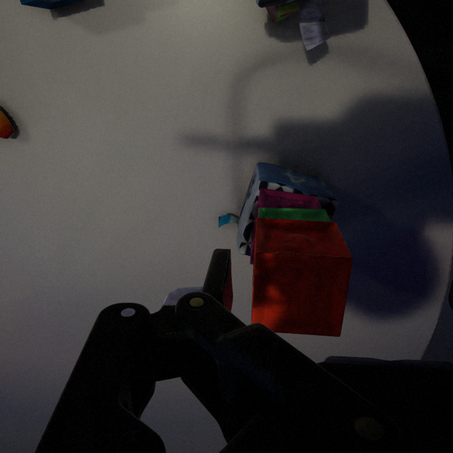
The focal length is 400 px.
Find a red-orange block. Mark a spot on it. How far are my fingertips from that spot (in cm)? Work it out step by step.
Where the fingertips would meet: pixel (334, 258), depth ≈ 16.8 cm
Red-orange block: pixel (314, 298), depth ≈ 23.5 cm
Forward = object depth − fingertip depth = 23.5 − 16.8 = 6.7 cm
Right of the fingertips ≈ 0.7 cm
Down from the fingertips ≈ 2.9 cm
Total distance = √(forward² + right² + down²) = √(6.7² + 0.7² + 2.9²) = 7.3 cm
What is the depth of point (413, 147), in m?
0.429
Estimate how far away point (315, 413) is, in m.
0.072
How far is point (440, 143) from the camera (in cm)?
42.5
